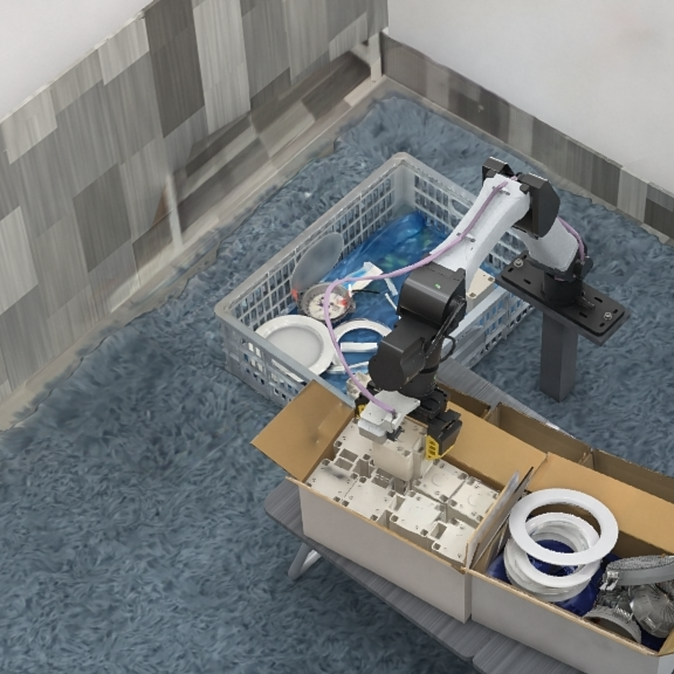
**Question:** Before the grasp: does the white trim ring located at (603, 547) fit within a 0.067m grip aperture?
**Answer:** no

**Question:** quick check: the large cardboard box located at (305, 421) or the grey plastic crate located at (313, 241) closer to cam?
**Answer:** the large cardboard box

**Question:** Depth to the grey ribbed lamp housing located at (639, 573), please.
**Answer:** about 2.80m

